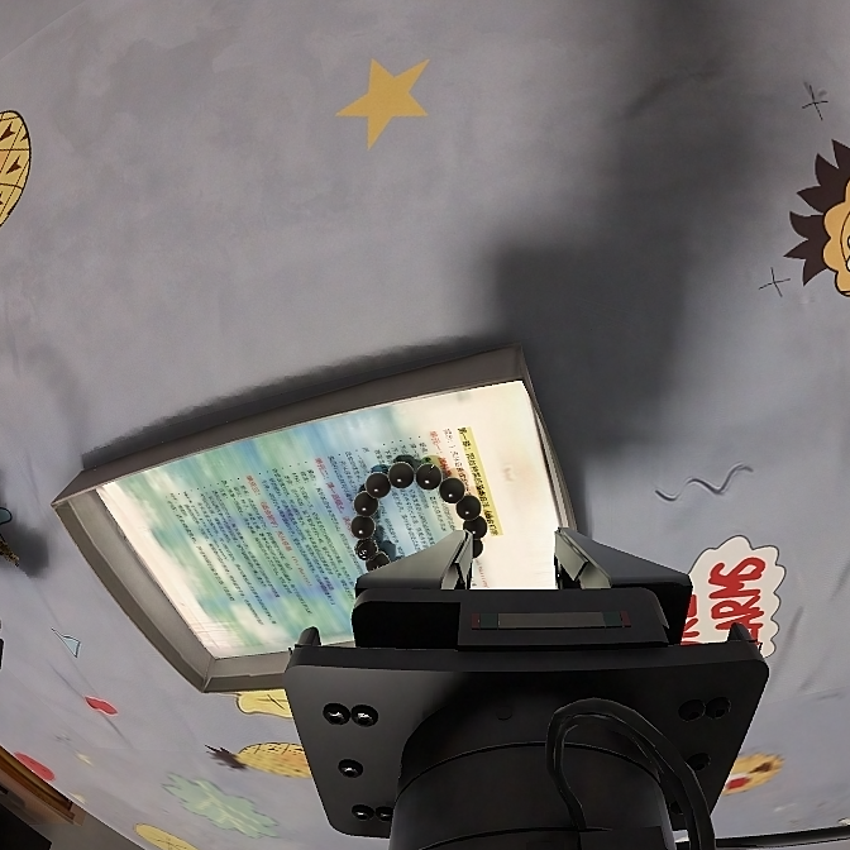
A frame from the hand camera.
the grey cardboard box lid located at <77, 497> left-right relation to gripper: left
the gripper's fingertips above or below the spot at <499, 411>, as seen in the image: below
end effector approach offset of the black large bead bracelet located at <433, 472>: 9 cm
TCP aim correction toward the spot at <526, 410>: right 1 cm and up 2 cm
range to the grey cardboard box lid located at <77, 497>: 31 cm
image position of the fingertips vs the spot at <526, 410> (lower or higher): lower
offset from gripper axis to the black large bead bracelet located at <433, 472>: left 4 cm and down 1 cm
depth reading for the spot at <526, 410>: 29 cm
